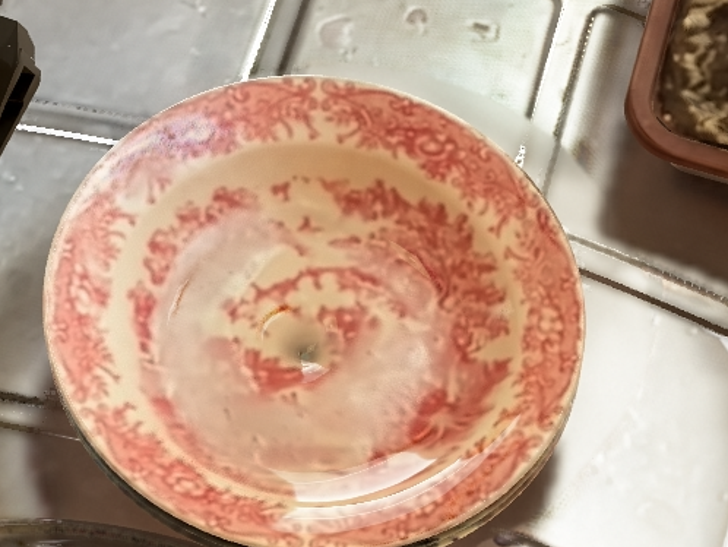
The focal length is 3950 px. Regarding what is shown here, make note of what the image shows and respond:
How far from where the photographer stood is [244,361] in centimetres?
167.9

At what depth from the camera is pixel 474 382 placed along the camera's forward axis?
1.68m

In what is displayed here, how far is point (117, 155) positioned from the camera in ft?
5.53

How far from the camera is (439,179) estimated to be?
5.607 feet

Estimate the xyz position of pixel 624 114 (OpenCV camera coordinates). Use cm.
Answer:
(11.4, -6.9, 172.9)

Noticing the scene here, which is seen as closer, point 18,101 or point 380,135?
point 18,101

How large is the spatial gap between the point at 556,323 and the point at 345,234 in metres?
0.11

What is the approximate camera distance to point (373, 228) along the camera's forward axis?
5.636ft

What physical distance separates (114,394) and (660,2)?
1.024ft

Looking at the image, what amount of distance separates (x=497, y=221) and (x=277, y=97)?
11.0 cm

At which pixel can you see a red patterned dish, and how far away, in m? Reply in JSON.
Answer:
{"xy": [395, 196], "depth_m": 1.716}

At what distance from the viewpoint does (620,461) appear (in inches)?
67.21

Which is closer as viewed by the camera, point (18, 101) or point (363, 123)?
point (18, 101)

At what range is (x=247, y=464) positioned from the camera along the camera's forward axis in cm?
165.2

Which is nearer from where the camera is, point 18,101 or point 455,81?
point 18,101

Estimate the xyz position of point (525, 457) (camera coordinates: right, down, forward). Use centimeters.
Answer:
(6.7, 7.6, 163.1)

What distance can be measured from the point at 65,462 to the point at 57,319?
0.241 ft

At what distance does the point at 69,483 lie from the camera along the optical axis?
1.68m
